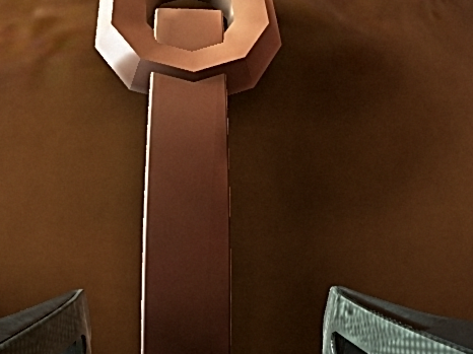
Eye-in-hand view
(1) What planar move lines the claw up with the spanner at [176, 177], no forward motion?
Solution: left: 0.008 m, then up: 0.027 m
(2) how much distance between gripper fingers and the surface at [207, 33]
Solution: about 0.091 m
(3) how far forward must the claw go to be level with the spanner
Solution: about 0.031 m
